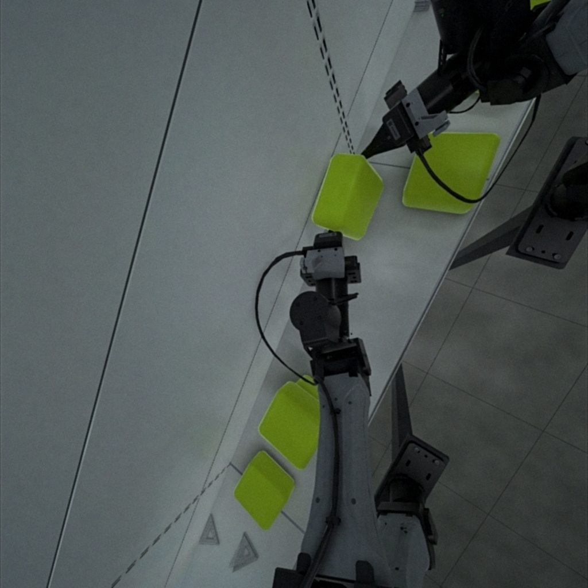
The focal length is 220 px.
Question: Report the point-to-point distance between the surface at <281, 568> and the large grey set square near <240, 563>. In centimetres, please.
Answer: 76 centimeters

Question: Tell me the distance from the viewpoint to the large grey set square near <240, 563>. In centimetres, please.
Answer: 65 centimeters

Question: the camera and the surface at <302, 552> more than 40 centimeters apart?
Answer: no

Question: need distance the surface at <476, 60> to the surface at <409, 583>
In centimetres, please.
Answer: 61 centimeters

Question: Of the surface at <447, 151> and the surface at <476, 60>, which one is farther from the camera?
Answer: the surface at <447, 151>

Question: i need the depth for the surface at <281, 568>
In centimetres, please.
Answer: 18 centimeters

Question: Which one is less deep in the scene, the surface at <513, 22> or the surface at <440, 72>?
Answer: the surface at <513, 22>

